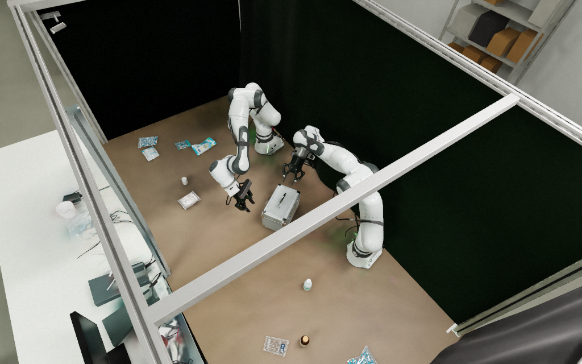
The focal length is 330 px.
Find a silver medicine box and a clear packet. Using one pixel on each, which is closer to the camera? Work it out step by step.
Silver medicine box: at (282, 207), depth ≈ 196.8 cm
Clear packet: at (281, 350), depth ≈ 163.9 cm
Comparison: 163.9 < 196.8
Closer to the camera: clear packet
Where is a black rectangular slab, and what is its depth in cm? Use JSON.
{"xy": [90, 350], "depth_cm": 135.5}
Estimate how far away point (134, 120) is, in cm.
244.5
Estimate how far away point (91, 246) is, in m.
1.92
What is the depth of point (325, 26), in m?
1.66
